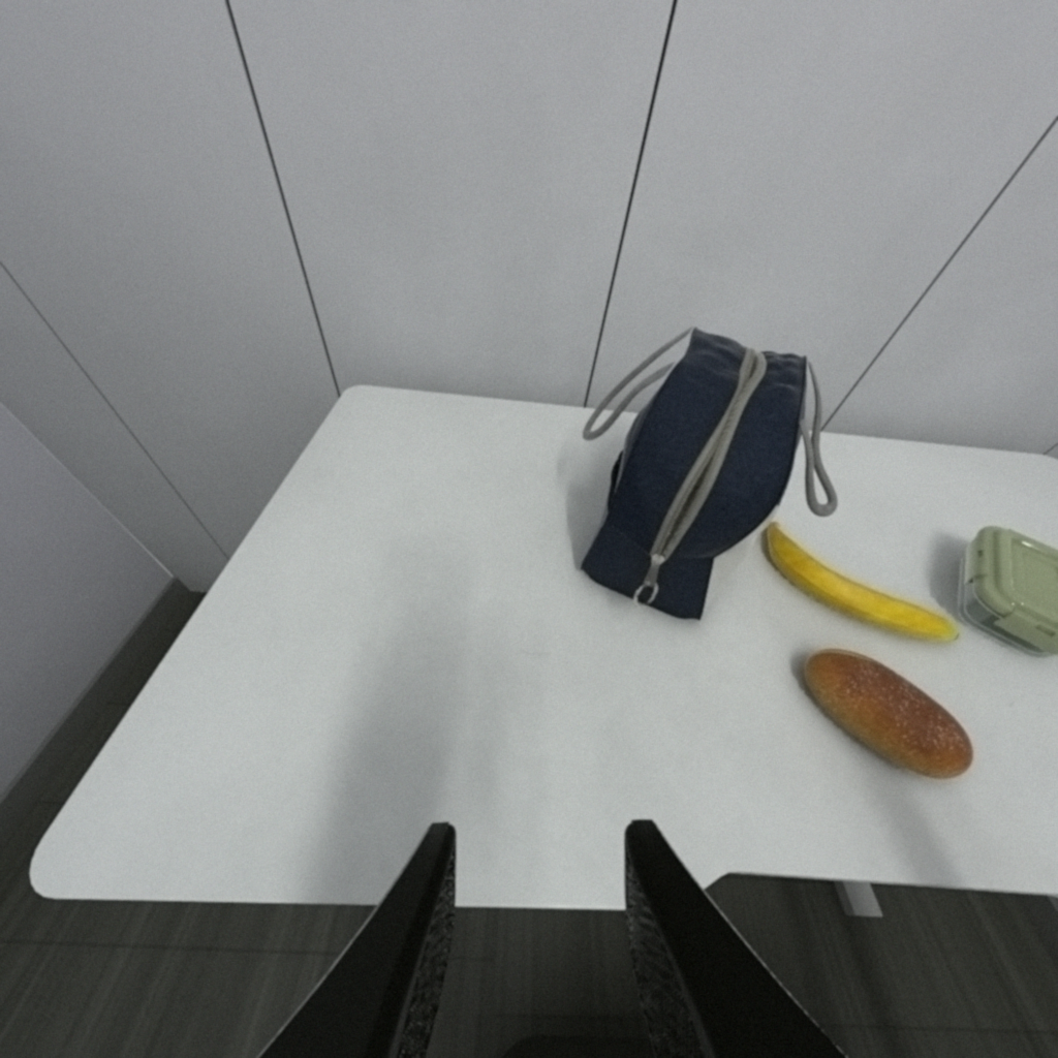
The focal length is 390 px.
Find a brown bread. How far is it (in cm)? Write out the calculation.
Pixel: (865, 707)
Endpoints: (866, 743), (910, 681)
Apparent span = sqrt((910 - 866)^2 + (743 - 681)^2) = 76 px
Actual span ≈ 6.2 cm
Depth = focal length * actual span / apparent span = 390 * 6.2 / 76 = 31.8 cm
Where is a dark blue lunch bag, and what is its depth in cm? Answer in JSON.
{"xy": [721, 487], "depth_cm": 28.4}
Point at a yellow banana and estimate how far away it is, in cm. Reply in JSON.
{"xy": [838, 590], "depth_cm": 40.7}
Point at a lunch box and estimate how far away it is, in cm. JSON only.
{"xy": [967, 599], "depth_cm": 42.5}
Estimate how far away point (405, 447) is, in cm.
54.0
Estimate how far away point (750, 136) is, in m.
0.433
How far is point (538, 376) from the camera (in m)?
0.645
